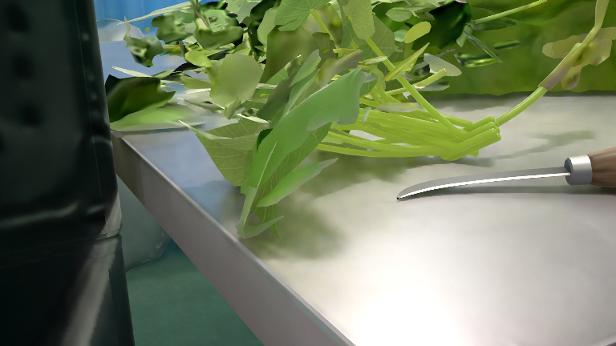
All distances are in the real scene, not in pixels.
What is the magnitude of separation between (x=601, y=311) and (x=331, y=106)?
0.127m

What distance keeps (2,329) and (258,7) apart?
1.341ft

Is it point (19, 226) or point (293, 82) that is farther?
point (19, 226)

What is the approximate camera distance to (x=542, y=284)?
0.836 feet

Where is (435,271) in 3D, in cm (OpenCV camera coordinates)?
(5.1, 3.9, 27.0)

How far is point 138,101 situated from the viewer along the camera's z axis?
559 mm

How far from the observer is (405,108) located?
0.394 meters

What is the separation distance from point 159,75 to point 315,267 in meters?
0.530

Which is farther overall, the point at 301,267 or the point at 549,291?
the point at 301,267

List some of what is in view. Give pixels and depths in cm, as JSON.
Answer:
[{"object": "green leaf", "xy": [134, 111], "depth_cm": 55.9}, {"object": "curved knife", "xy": [595, 168], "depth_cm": 34.8}]

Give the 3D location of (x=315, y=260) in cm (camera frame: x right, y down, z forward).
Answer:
(0.3, 3.7, 28.5)

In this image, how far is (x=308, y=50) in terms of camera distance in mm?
389

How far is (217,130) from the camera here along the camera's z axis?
374 mm

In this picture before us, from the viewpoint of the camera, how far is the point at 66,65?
42.6 centimetres

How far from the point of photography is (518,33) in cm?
63.8

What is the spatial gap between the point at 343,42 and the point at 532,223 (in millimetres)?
157

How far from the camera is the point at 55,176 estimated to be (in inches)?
17.28

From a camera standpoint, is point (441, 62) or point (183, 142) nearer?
point (441, 62)
